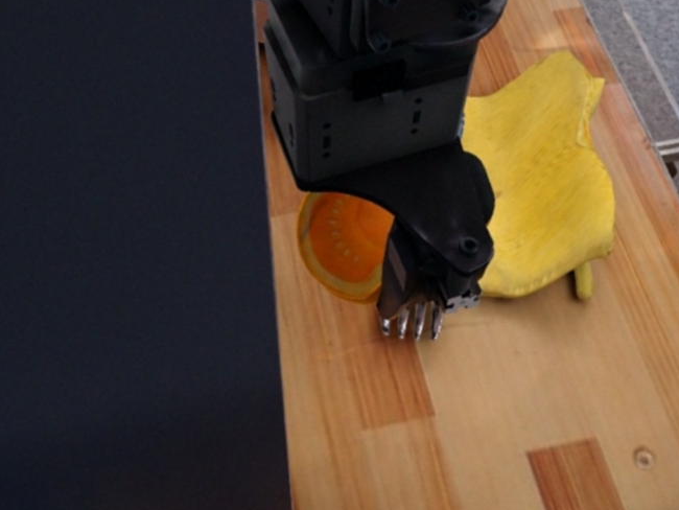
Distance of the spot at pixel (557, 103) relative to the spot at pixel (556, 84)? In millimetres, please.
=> 11 mm.
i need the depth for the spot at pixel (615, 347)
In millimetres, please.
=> 381 mm.
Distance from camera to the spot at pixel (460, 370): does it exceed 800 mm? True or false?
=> False.
